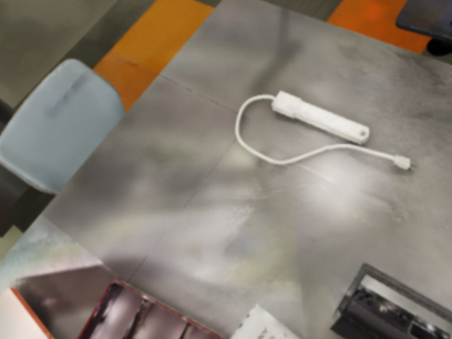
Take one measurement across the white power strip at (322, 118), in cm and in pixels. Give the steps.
Real span ≈ 26.0 cm
Opposite edges: (274, 99), (368, 137)
Span in the image = √((368 - 274)² + (137 - 99)²) = 101 px
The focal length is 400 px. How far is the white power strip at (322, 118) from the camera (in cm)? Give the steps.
Distance = focal length × real span / span in the image = 400 × 26.0 / 101 = 103.0 cm
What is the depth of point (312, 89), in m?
1.077
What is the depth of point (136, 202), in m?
1.041
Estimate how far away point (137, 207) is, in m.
1.033
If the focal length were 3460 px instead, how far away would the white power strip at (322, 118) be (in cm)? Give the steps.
Distance = focal length × real span / span in the image = 3460 × 26.0 / 101 = 890.7 cm
